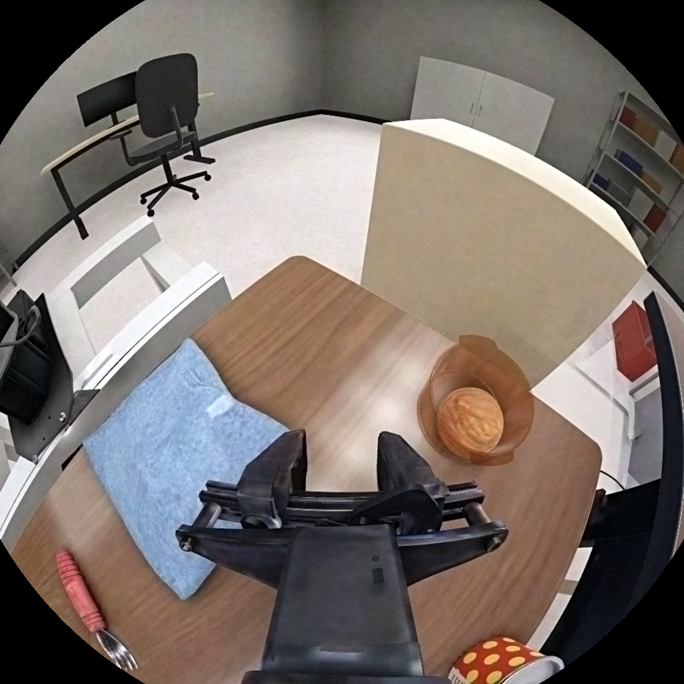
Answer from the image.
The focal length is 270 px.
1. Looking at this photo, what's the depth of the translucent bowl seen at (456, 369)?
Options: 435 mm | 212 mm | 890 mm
212 mm
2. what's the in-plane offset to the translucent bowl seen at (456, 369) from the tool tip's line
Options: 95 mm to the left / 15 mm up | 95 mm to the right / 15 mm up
95 mm to the right / 15 mm up
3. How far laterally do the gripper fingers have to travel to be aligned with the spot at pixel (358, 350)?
13 mm to the right
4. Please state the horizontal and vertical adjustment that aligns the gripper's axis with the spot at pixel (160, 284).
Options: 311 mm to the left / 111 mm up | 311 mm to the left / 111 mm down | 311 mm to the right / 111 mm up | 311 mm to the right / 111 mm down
311 mm to the left / 111 mm up
